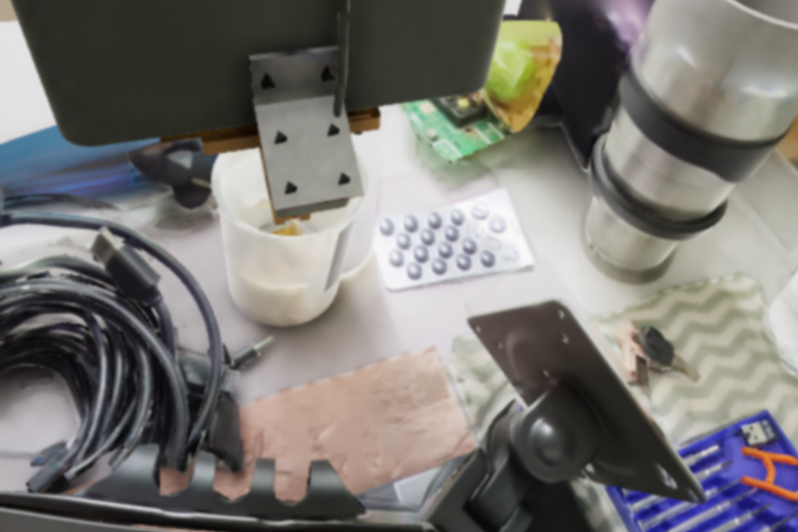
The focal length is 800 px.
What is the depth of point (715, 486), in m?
0.45
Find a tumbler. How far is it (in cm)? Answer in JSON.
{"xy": [789, 5], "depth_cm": 46.6}
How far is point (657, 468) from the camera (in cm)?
36.3
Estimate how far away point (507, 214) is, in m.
0.56
